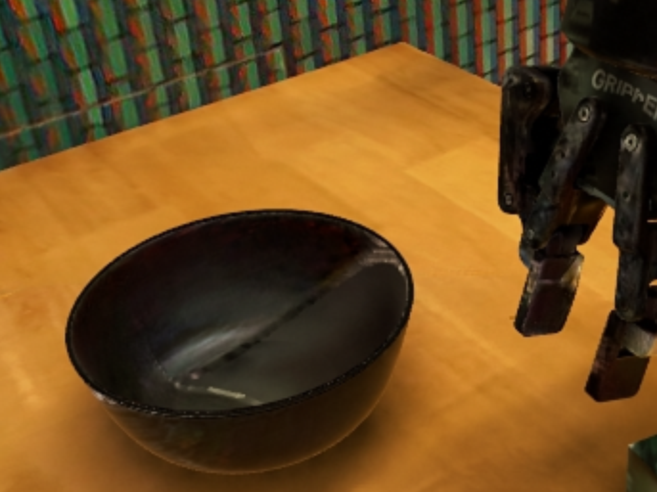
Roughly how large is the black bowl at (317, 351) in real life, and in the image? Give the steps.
True size ≈ 16.4 cm
Edge pixels: (84, 382), (413, 300)
Size in pixels = sqrt((413 - 84)^2 + (382 - 300)^2) = 339 px
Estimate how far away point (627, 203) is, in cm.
33.6
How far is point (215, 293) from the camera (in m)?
0.563
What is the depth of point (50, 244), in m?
0.682
